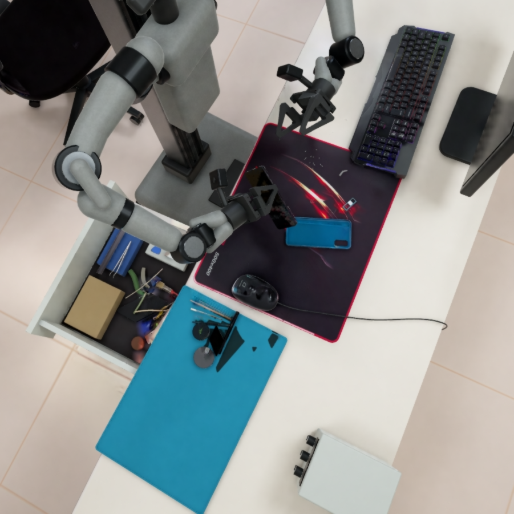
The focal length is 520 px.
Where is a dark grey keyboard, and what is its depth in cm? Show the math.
Pixel: (391, 99)
Edge pixels: (372, 88), (429, 107)
Size in pixels = √((429 − 372)² + (107 − 88)²) = 60 px
Real size ≈ 16.3 cm
Distance = focal length × real size / size in pixels = 520 × 16.3 / 60 = 141.3 cm
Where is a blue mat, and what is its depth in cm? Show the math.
Pixel: (207, 413)
Edge pixels: (136, 370), (245, 427)
Size in pixels = √((245 − 136)² + (427 − 370)²) = 123 px
Real size ≈ 30.0 cm
Distance = focal length × real size / size in pixels = 520 × 30.0 / 123 = 126.8 cm
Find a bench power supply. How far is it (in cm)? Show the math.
Pixel: (372, 480)
Edge pixels: (300, 458), (391, 503)
Size in pixels = √((391 − 300)² + (503 − 458)²) = 102 px
Real size ≈ 20.4 cm
Distance = focal length × real size / size in pixels = 520 × 20.4 / 102 = 104.0 cm
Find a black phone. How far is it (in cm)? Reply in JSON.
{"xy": [283, 214], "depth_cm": 124.4}
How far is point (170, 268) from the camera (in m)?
1.550
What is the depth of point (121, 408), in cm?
129.0
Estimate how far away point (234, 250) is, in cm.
137.9
